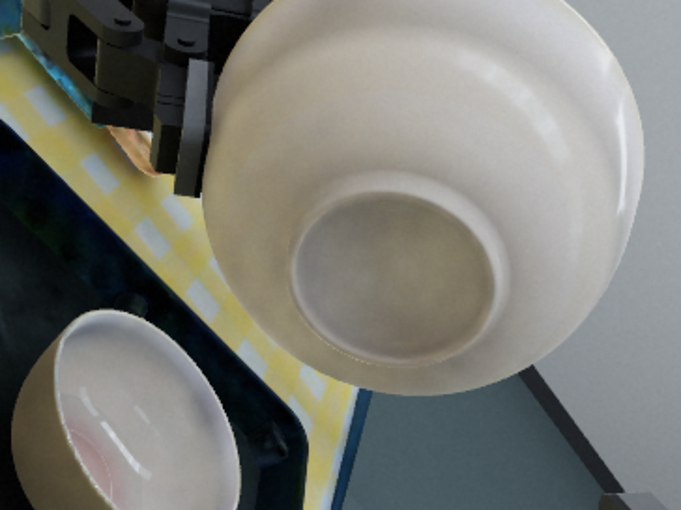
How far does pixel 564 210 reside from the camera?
201mm

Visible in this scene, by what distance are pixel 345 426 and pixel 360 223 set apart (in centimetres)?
55.0

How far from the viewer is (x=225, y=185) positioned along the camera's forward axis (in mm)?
218

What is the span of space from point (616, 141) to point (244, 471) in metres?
0.41

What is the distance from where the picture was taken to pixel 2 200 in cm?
51.9

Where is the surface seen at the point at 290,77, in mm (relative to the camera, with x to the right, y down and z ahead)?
(-11, -39, 206)

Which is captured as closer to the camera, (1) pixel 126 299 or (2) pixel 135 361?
(2) pixel 135 361

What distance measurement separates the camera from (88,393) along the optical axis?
0.47 meters

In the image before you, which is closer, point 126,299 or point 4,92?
point 126,299

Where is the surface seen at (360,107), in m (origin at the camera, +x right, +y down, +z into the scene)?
(0.004, -0.031, 0.197)

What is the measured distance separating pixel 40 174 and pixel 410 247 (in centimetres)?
35.7

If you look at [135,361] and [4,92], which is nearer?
[135,361]

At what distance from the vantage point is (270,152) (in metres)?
0.21

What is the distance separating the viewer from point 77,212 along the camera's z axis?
523mm

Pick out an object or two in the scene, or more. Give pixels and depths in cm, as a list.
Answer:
- bowl [459, 195]: 19.7 cm

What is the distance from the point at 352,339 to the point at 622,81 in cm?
9.1

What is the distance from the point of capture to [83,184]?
1.990 feet

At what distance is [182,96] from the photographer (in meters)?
0.24
